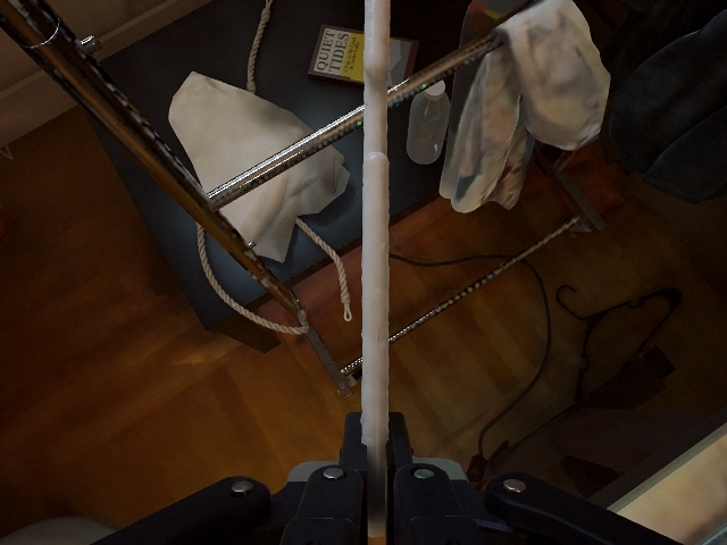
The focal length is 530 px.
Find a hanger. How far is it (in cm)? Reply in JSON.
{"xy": [676, 296], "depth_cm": 129.8}
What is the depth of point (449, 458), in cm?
123.3
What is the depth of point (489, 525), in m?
0.103
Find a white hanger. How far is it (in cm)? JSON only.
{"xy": [377, 204], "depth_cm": 13.5}
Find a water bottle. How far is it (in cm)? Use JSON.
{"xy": [429, 144], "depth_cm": 83.4}
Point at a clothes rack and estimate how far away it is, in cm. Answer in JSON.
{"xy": [47, 40], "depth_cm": 24.4}
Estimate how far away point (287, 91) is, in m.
0.960
